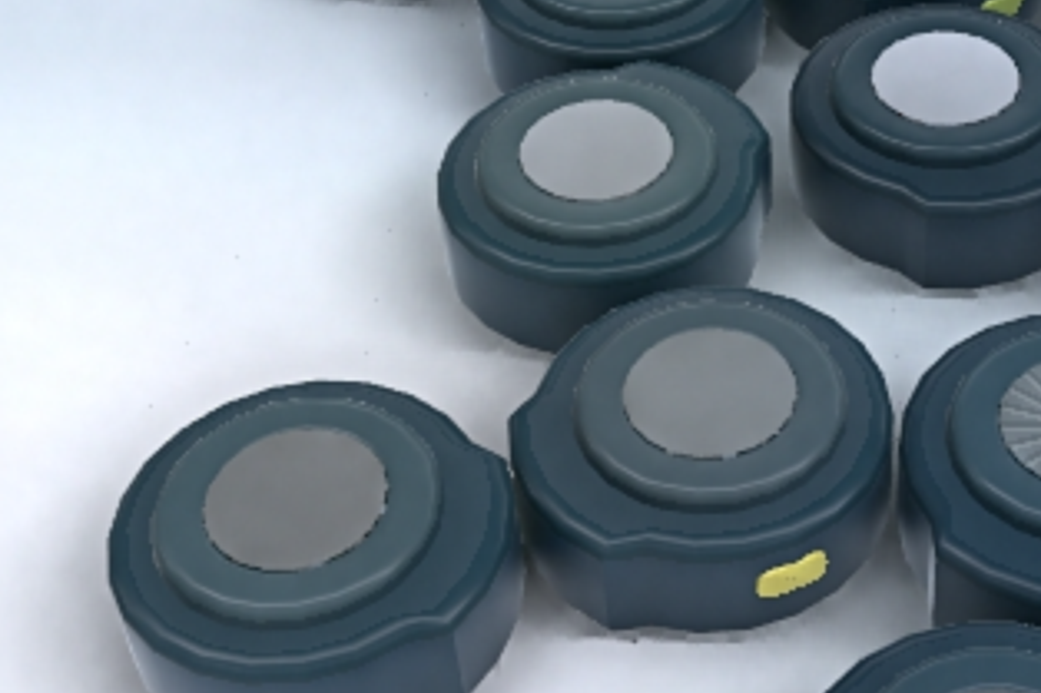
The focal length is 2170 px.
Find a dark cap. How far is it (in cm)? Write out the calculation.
Pixel: (571, 240)
Edge pixels: (444, 252), (768, 138)
Size in the image = √((768 - 444)² + (252 - 138)²) = 343 px
True size ≈ 3.1 cm
Distance = focal length × true size / size in the image = 2170 × 3.1 / 343 = 19.6 cm
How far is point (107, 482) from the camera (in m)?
0.183
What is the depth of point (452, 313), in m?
0.197
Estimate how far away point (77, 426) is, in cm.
18.7
